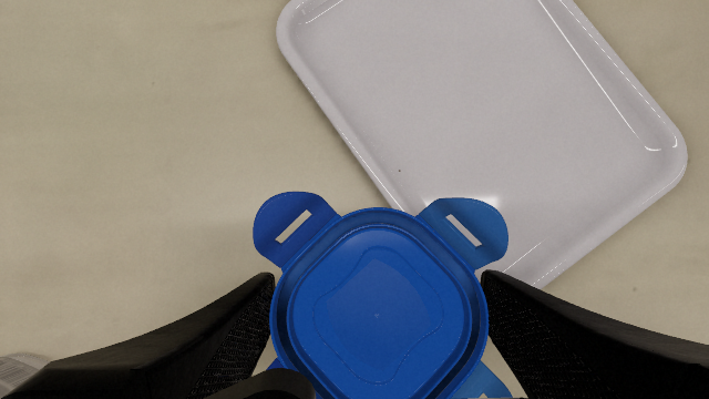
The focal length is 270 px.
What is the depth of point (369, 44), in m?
0.20
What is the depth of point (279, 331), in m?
0.11
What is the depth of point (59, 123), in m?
0.19
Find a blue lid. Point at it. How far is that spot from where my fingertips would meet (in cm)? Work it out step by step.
Where the fingertips would meet: pixel (377, 291), depth: about 11.5 cm
Blue lid: pixel (332, 290), depth: about 11.3 cm
Ahead = object depth - fingertip depth = 11.3 - 11.5 = -0.2 cm
Right of the fingertips: about -1.9 cm
Down from the fingertips: about -0.1 cm
Straight-line distance = sqrt(ahead^2 + right^2 + down^2) = sqrt((-0.2)^2 + (-1.9)^2 + (-0.1)^2) = 1.9 cm
